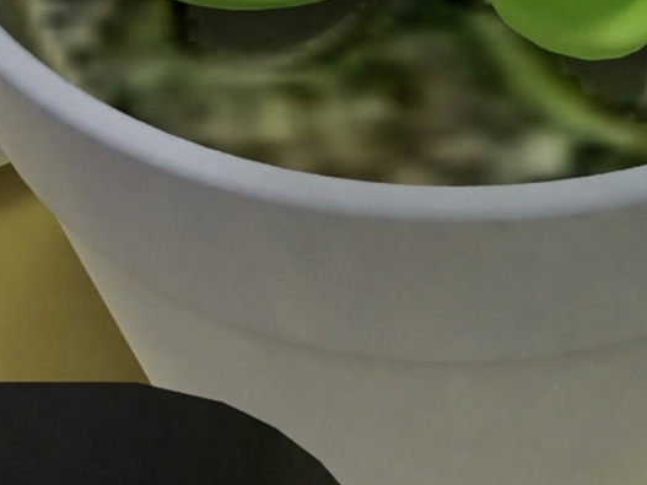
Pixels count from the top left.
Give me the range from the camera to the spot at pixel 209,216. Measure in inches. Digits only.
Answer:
4.1
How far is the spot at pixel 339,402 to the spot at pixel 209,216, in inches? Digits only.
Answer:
1.1
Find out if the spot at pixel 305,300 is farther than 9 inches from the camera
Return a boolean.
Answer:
false
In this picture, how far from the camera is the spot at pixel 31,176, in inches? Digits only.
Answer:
4.8
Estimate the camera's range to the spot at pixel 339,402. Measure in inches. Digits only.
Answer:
5.0
